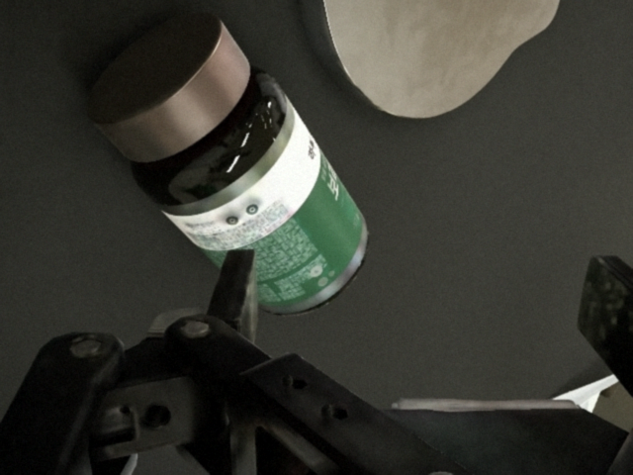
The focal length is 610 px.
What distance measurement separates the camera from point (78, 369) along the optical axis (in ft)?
0.329

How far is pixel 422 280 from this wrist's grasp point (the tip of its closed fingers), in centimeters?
23.0

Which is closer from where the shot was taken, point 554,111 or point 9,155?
point 9,155

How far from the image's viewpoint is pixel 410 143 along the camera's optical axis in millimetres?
340

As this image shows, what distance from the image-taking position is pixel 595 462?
8.5cm

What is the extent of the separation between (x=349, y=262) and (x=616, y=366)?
126mm

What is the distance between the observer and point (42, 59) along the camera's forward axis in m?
0.213

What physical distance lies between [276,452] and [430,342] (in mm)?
348

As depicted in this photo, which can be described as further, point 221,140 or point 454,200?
point 454,200

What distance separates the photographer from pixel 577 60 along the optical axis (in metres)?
0.405

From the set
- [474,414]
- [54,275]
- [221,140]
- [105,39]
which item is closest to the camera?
[474,414]

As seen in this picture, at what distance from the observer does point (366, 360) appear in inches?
15.50

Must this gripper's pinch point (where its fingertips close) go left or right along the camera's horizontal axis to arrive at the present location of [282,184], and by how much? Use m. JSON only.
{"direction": "left", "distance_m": 0.039}

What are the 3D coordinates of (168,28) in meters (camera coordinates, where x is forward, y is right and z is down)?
(0.216, -0.052, -0.074)

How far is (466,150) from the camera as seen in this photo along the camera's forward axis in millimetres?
372

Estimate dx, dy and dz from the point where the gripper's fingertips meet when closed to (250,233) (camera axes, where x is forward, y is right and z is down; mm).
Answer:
(49, -50, -10)

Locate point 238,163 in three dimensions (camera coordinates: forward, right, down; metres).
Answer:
(0.202, -0.026, -0.024)

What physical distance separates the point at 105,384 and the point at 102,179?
0.517 feet

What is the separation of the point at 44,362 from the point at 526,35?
0.309m

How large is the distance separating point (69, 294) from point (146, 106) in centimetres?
10.5

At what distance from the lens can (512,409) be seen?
3.85 inches

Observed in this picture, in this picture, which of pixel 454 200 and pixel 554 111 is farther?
pixel 554 111

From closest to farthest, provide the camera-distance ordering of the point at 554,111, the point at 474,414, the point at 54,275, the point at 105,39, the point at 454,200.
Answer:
the point at 474,414 → the point at 105,39 → the point at 54,275 → the point at 454,200 → the point at 554,111

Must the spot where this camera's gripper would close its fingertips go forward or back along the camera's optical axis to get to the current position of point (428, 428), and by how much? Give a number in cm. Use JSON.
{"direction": "back", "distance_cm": 7.9}

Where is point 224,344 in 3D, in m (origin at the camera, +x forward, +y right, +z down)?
(0.108, -0.016, 0.019)

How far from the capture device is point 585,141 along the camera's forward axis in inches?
17.71

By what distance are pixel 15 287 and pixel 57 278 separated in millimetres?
16
